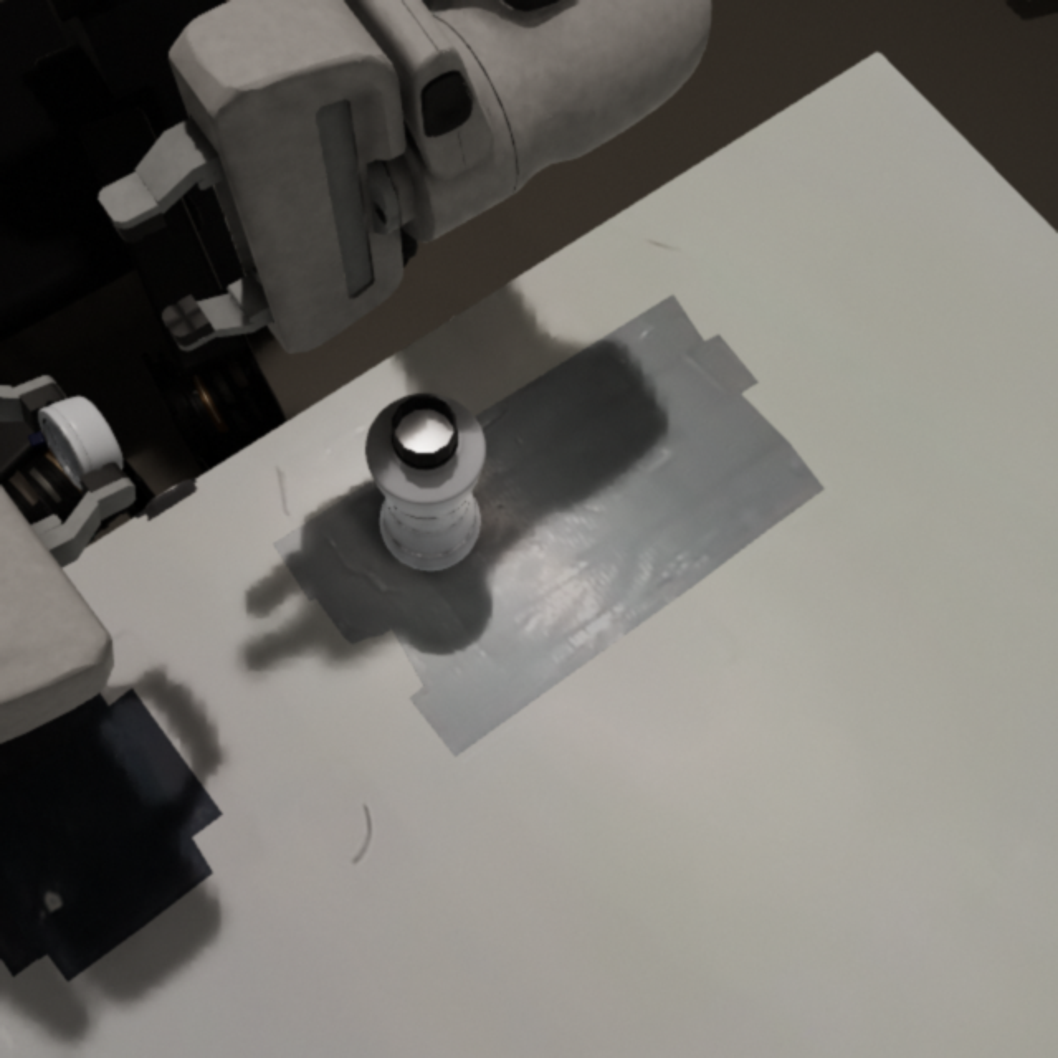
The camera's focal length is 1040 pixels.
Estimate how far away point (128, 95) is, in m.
1.07
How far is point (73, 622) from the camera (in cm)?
40.8
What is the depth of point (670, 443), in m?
0.75
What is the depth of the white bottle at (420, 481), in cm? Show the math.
Actual span ≈ 5.5 cm
Opposite edges: (375, 481), (477, 481)
Apparent span = 477 - 375 = 102 px
Distance = focal length · actual span / apparent span = 1040 · 5.5 / 102 = 56.1 cm
